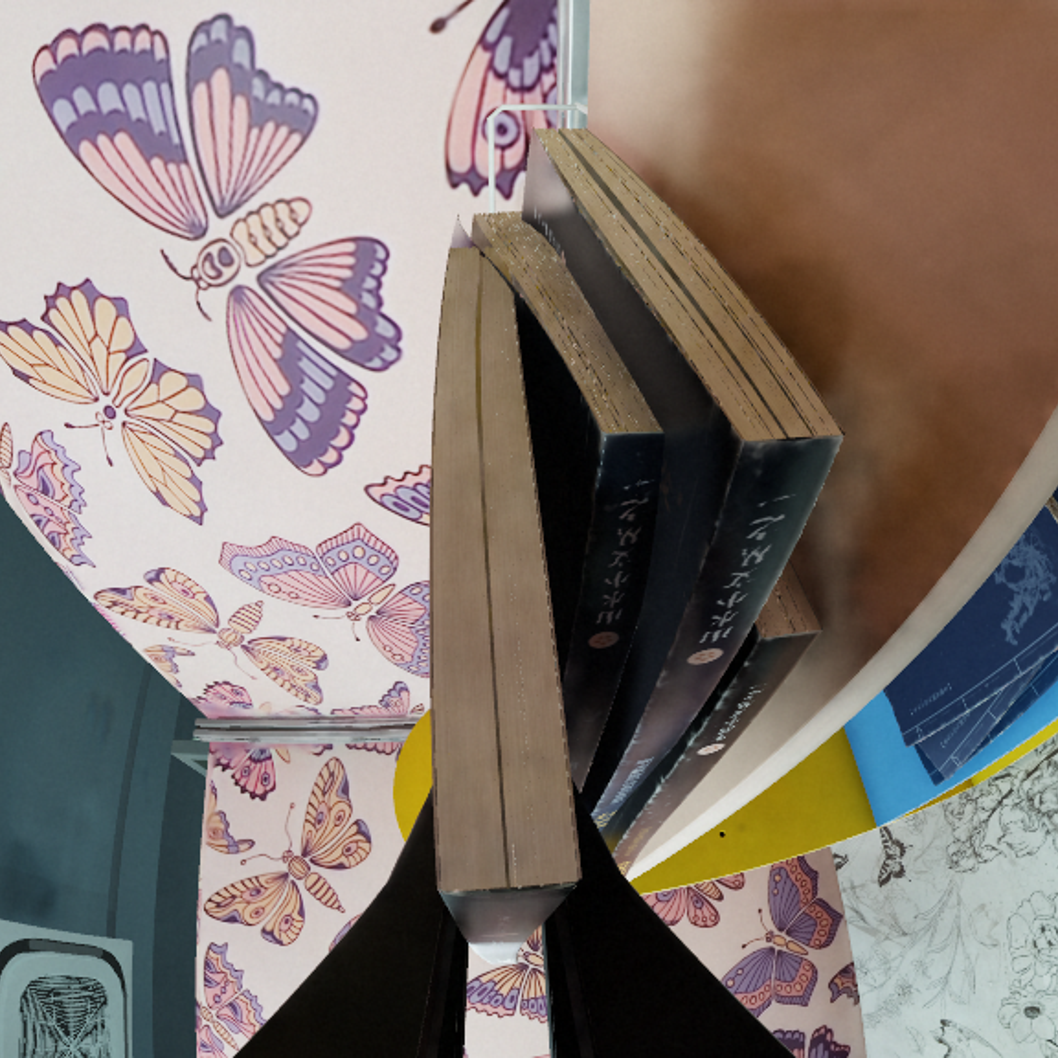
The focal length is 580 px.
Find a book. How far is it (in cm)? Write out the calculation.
Pixel: (500, 652)
Edges: (430, 611), (550, 599)
Apparent size = sqrt((550 - 430)**2 + (611 - 599)**2) = 121 px
Real size ~ 1.2 cm
Depth = focal length * real size / apparent size = 580 * 1.2 / 121 = 5.8 cm
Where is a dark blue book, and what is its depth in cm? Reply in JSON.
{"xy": [739, 478], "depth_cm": 5.2}
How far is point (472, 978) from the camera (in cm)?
60.7
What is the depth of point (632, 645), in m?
0.103
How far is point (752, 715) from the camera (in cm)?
10.0
